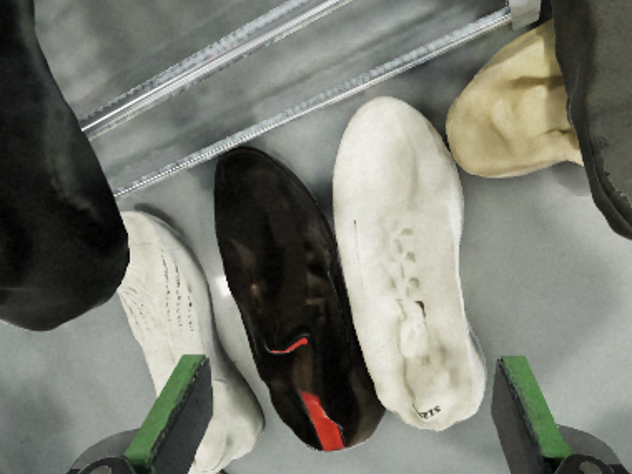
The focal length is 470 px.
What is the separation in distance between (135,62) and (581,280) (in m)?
0.417

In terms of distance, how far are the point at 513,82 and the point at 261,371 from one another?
30.2cm

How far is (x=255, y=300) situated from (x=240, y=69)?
193 millimetres

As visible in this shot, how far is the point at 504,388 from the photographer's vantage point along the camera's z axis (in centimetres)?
12.7

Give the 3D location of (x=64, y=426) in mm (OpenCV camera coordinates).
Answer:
(-304, 233, 620)

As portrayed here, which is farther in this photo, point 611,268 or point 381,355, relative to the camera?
point 381,355

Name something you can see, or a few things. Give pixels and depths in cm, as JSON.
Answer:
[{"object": "white sneaker", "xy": [429, 375], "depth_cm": 33.9}]

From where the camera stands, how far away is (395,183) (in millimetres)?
349

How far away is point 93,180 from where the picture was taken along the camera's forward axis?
8.14 inches

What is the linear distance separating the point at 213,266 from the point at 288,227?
0.117m

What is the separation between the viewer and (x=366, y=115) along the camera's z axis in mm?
333

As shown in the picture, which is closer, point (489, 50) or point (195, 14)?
point (489, 50)

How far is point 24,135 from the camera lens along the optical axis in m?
0.189

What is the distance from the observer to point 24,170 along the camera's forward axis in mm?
186

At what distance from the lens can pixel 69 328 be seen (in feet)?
1.867

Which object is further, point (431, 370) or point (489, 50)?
point (431, 370)

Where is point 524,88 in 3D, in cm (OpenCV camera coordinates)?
(12.9, -9.1, 27.2)

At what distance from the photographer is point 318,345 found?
1.269ft
